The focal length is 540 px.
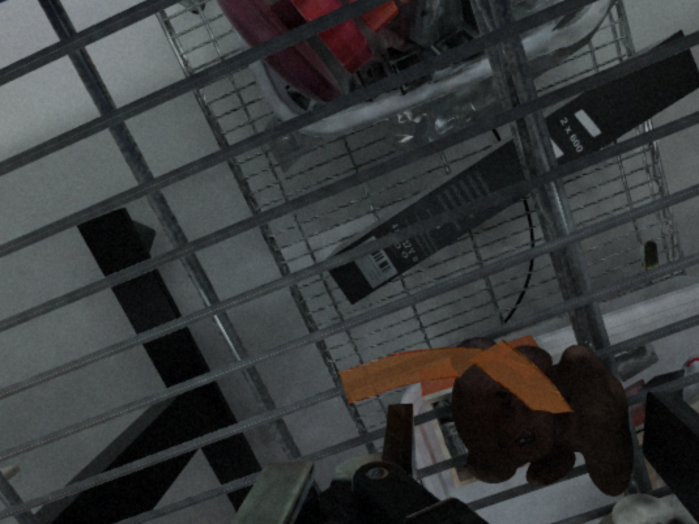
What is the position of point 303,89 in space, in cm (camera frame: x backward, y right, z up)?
(-53.3, -3.3, 15.0)

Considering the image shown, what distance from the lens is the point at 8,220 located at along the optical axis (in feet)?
3.150

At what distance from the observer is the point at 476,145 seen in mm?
844

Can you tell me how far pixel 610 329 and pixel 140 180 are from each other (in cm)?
53.8

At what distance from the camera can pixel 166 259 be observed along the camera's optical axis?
0.177 m

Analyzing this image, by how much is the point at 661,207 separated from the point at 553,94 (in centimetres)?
4.7

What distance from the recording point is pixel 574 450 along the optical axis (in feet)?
0.495

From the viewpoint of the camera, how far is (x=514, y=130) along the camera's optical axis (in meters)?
0.181

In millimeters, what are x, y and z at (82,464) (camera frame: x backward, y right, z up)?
(-1029, -478, -383)

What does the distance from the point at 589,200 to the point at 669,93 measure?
11.02 inches

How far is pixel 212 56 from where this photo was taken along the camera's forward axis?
87.6 cm

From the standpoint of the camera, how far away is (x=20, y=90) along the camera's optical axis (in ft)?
3.023

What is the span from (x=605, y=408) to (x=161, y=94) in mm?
156

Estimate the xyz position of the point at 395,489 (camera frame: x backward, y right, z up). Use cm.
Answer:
(-10.4, 1.0, -4.7)

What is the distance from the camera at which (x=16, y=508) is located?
0.662 feet

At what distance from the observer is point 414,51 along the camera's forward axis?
0.572m
